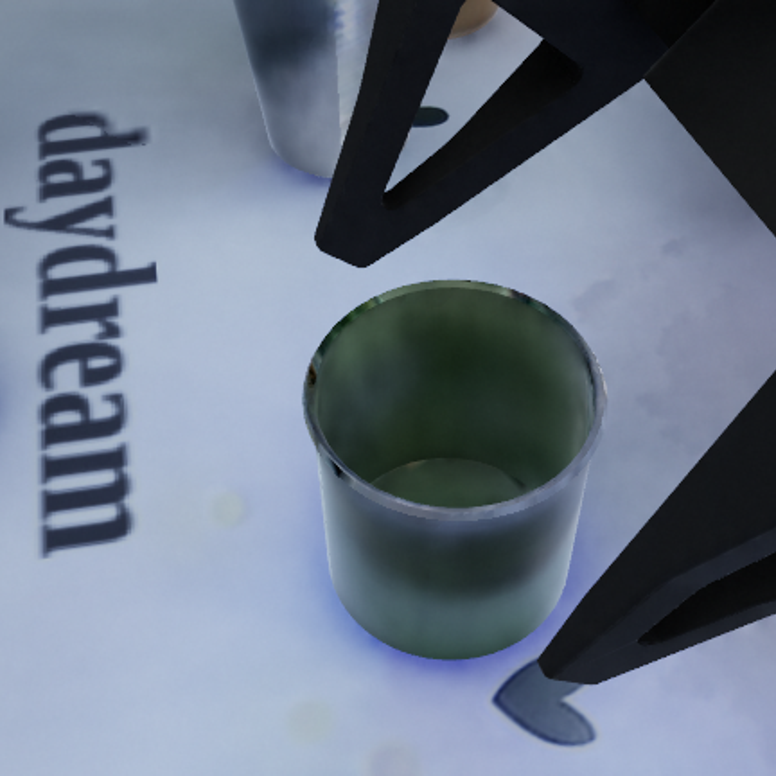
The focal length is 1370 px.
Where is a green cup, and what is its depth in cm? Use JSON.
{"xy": [437, 546], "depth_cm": 33.2}
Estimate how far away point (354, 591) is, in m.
0.371
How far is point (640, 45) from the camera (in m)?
0.273
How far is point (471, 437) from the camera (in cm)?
41.1
